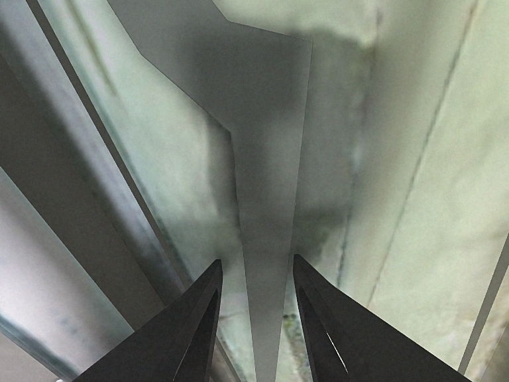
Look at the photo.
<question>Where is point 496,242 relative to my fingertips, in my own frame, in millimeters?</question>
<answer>141 right; 10 up; 7 forward</answer>
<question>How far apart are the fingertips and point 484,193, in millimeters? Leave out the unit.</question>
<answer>125</answer>
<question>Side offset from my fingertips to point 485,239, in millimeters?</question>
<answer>133 right</answer>
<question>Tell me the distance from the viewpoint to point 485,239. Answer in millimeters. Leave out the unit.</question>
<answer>112</answer>
